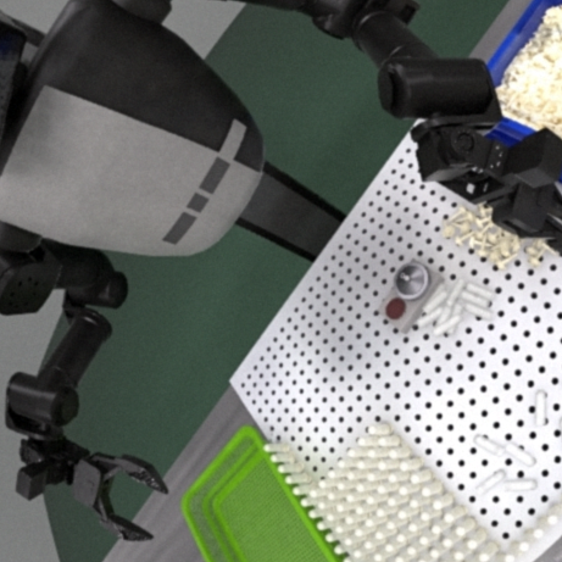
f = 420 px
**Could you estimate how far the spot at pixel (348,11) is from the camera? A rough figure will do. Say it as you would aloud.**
twenty-one inches

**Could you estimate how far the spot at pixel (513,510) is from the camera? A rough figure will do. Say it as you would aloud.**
seventeen inches

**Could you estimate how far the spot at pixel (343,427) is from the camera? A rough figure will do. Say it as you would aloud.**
twenty-six inches

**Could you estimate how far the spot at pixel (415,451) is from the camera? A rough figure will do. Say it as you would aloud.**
twenty-two inches

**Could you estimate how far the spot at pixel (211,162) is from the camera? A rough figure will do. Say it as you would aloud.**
twenty inches

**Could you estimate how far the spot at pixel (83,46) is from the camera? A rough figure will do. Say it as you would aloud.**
fourteen inches

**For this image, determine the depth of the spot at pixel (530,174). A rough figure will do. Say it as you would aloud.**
thirteen inches

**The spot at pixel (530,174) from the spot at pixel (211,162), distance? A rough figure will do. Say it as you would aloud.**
fourteen inches

